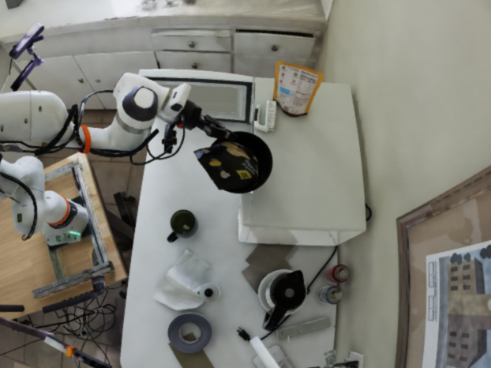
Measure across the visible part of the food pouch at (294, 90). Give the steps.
Physical span ≈ 12.8 cm
Edge pixels: (274, 85), (314, 96)
Span in pixels = sqrt((314 - 274)^2 + (96 - 85)^2) = 41 px
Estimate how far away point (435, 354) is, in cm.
40.5
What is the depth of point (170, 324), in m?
1.007
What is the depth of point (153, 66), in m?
1.767
